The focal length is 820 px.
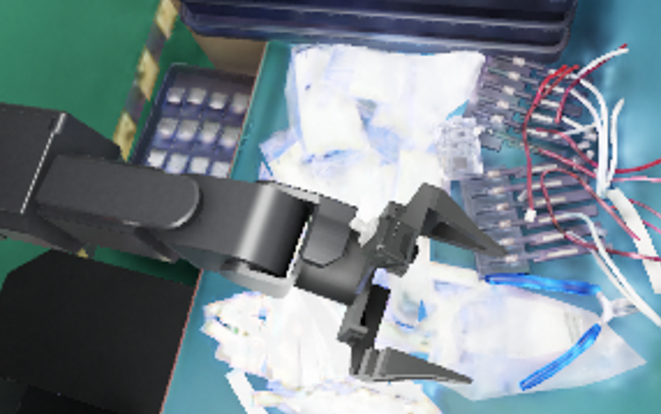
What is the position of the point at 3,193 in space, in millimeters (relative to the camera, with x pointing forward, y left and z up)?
(664, 262, 11)

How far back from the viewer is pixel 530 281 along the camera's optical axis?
0.696 m

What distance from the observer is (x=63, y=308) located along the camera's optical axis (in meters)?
1.413

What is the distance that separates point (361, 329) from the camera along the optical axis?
564mm

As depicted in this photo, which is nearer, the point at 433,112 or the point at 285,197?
the point at 285,197

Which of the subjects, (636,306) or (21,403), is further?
(21,403)

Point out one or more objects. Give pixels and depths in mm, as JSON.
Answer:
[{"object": "translucent bag", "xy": [504, 341], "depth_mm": 688}]

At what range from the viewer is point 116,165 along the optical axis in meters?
0.635

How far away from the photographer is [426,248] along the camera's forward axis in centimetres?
72.9

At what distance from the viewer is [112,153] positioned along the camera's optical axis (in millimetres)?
728

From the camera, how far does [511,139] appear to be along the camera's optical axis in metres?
0.748

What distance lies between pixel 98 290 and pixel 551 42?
3.045 feet

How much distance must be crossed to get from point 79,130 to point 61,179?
0.059 metres

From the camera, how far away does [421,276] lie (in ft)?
2.359

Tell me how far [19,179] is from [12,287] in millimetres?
857

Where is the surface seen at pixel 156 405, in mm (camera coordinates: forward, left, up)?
(1319, 280, -320)

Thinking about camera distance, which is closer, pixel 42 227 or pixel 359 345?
pixel 359 345

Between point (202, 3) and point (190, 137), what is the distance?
782mm
